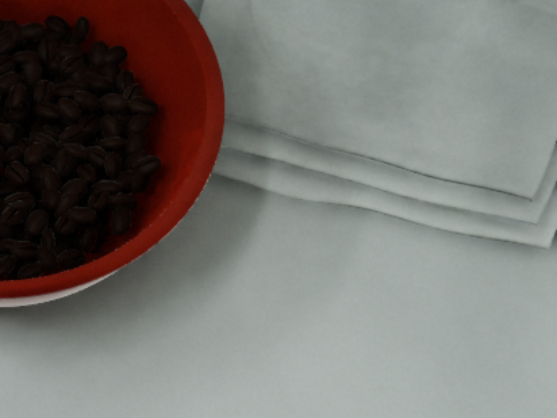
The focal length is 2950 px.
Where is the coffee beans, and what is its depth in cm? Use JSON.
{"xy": [41, 125], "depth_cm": 109.8}
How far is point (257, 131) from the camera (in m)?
1.111
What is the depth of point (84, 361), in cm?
106.6
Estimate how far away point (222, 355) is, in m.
1.068
